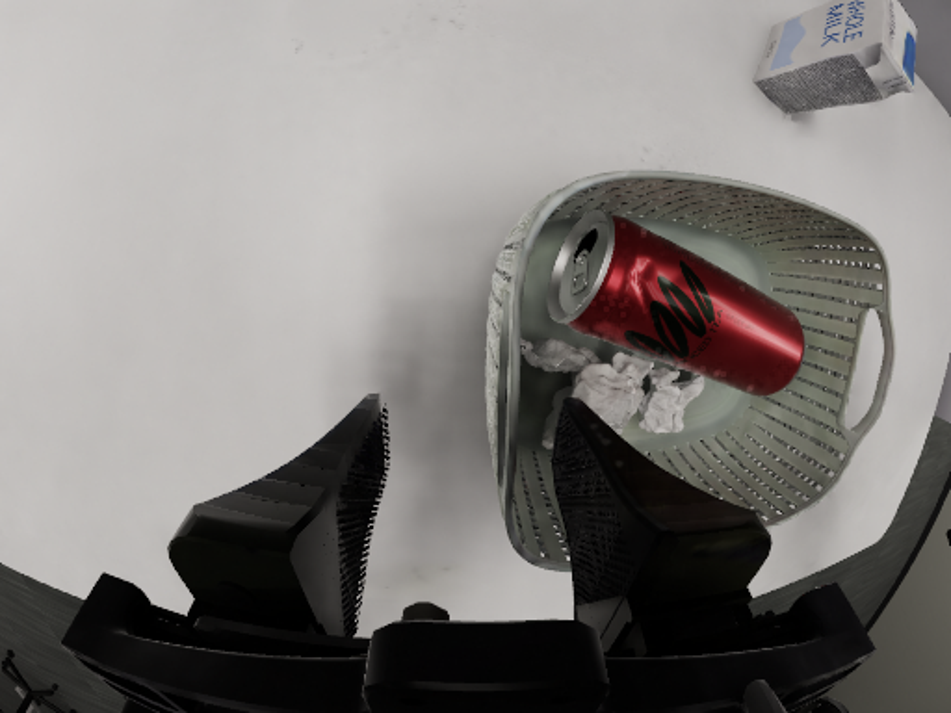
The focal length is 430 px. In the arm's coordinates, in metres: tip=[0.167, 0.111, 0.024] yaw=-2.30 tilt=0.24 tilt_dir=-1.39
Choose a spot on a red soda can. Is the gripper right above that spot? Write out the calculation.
Red soda can: pixel (612, 272)
Spot straight below the gripper: (443, 343)
Error right in the picture ≈ 0.060 m
Error up in the picture ≈ 0.043 m
Picture right, in the arm's axes = (cos(yaw), sin(yaw)) = (cos(-2.30), sin(-2.30)) = (-0.666, -0.746)
Picture up, in the arm's axes = (-sin(yaw), cos(yaw)) = (0.746, -0.666)
Move = error right * picture right + error up * picture up = 0.060 * (-0.666, -0.746) + 0.043 * (0.746, -0.666) = (-0.008, -0.073) m
New position = tip + move = (0.167, 0.111) + (-0.008, -0.073) = (0.159, 0.038) m
Length of the move = sqrt((-0.008)^2 + (-0.073)^2) = 0.073 m
Lined up (within 0.02 m)? 0.073 >= 0.02, so no
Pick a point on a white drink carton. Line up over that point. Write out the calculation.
White drink carton: pixel (825, 47)
Spot straight below the gripper: (443, 343)
Error right in the picture ≈ 0.201 m
Error up in the picture ≈ 0.188 m
Picture right, in the arm's axes = (cos(yaw), sin(yaw)) = (cos(-2.30), sin(-2.30)) = (-0.666, -0.746)
Picture up, in the arm's axes = (-sin(yaw), cos(yaw)) = (0.746, -0.666)
Move = error right * picture right + error up * picture up = 0.201 * (-0.666, -0.746) + 0.188 * (0.746, -0.666) = (0.006, -0.275) m
New position = tip + move = (0.167, 0.111) + (0.006, -0.275) = (0.173, -0.164) m
Length of the move = sqrt(0.006^2 + (-0.275)^2) = 0.275 m
Lined up to begin with (within 0.02 m)? 0.275 >= 0.02, so no
